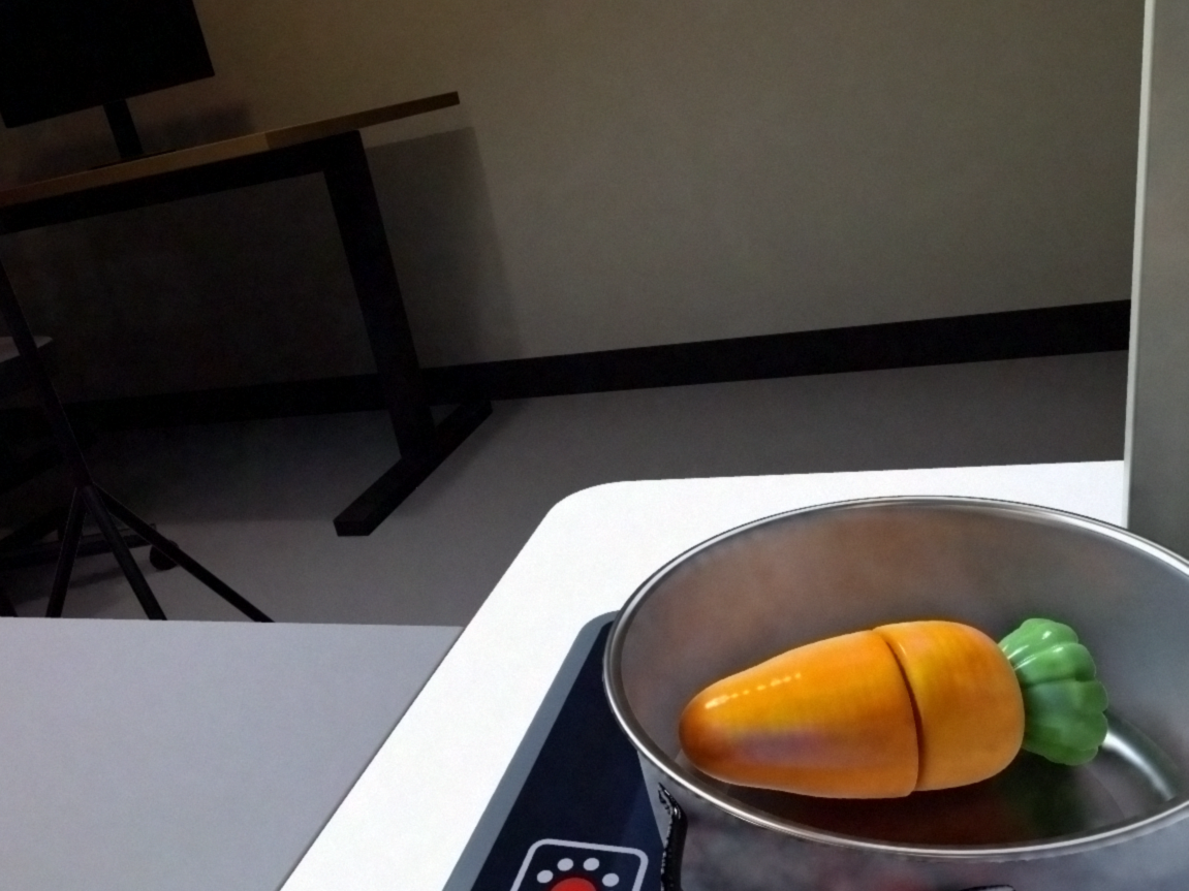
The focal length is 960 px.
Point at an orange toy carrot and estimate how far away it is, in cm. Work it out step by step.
Pixel: (831, 732)
Edge pixels: (683, 749), (1094, 674)
Span in pixels = √((1094 - 683)² + (749 - 674)²) = 418 px
True span ≈ 8.8 cm
Depth = focal length · true span / span in pixels = 960 · 8.8 / 418 = 20.2 cm
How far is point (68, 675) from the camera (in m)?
0.62
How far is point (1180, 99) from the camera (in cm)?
21.4
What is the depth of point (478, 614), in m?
0.34
